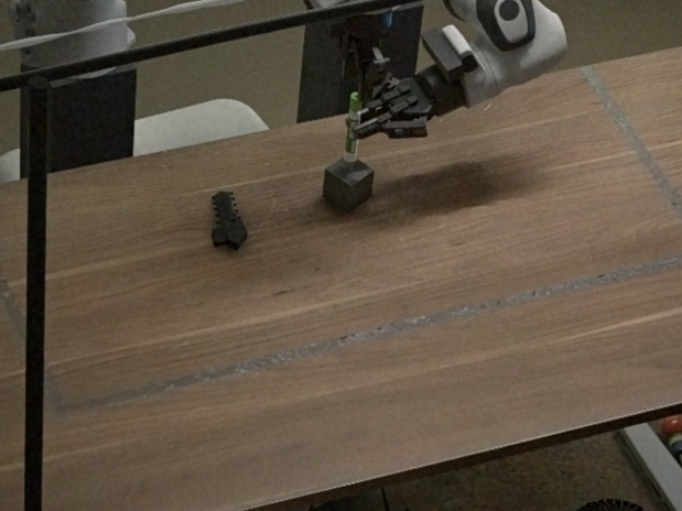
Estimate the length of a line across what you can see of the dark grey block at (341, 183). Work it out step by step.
Physical size ≈ 7.3 cm
Edge pixels: (324, 181), (372, 187)
Size in pixels = √((372 - 324)² + (187 - 181)²) = 48 px
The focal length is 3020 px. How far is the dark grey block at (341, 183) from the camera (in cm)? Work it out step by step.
Distance = focal length × physical size / size in pixels = 3020 × 7.3 / 48 = 459.3 cm
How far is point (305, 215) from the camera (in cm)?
449.9
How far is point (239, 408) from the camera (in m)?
4.198
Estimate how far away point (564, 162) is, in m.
4.645
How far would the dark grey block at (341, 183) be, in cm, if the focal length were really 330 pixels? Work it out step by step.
Distance = focal length × physical size / size in pixels = 330 × 7.3 / 48 = 50.2 cm
